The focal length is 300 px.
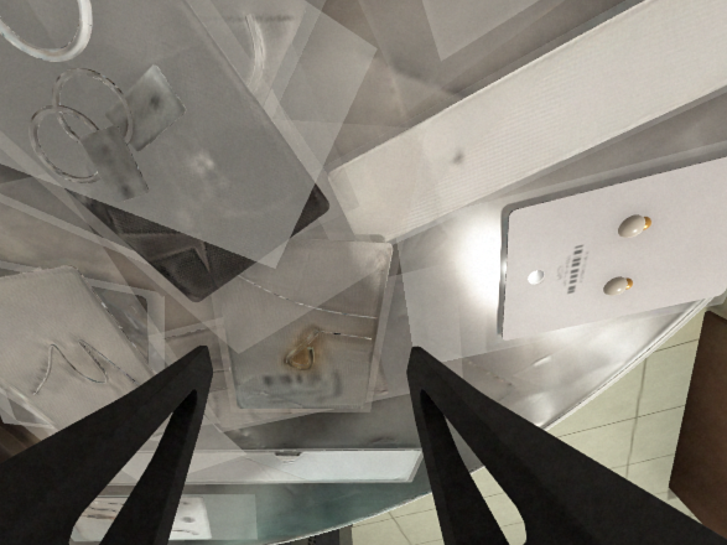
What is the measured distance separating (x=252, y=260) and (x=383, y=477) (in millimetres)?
153

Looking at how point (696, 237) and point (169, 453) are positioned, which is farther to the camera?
point (696, 237)

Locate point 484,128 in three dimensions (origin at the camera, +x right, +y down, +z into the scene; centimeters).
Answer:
(3.1, -4.0, 8.8)

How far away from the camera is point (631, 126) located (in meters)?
0.096

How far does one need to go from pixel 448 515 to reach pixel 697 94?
132 millimetres

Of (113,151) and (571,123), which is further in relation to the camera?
(571,123)

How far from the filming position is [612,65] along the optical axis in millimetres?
87

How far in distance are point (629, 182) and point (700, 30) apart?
0.037m

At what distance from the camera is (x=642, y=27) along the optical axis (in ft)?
0.274

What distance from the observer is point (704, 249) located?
0.401 ft

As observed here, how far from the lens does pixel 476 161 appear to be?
0.093m

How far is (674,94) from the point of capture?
9.3cm

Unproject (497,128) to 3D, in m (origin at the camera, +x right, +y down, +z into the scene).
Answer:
(0.035, -0.040, 0.089)

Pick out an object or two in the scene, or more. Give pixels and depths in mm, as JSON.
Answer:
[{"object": "white earring card", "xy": [642, 258], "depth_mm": 120}, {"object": "clear packet", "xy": [336, 261], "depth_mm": 94}, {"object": "long white card", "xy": [617, 92], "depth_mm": 90}]

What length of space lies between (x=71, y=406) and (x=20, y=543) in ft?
0.337

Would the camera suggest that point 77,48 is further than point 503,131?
No

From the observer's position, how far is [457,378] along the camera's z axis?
0.089 meters

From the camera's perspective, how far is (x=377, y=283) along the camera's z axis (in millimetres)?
104
